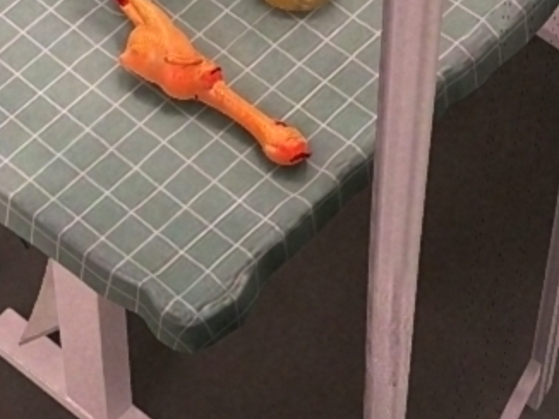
- depth to the orange rubber chicken at [179, 72]: 10 feet.
- depth to pixel [52, 133]: 10 feet.
- depth to pixel [144, 244]: 10 feet.
- depth to pixel [156, 241]: 10 feet.
- depth to pixel [156, 167]: 10 feet.
- depth to pixel [165, 325]: 10 feet.
- sensor-to-pixel [66, 151] distance: 10 feet.
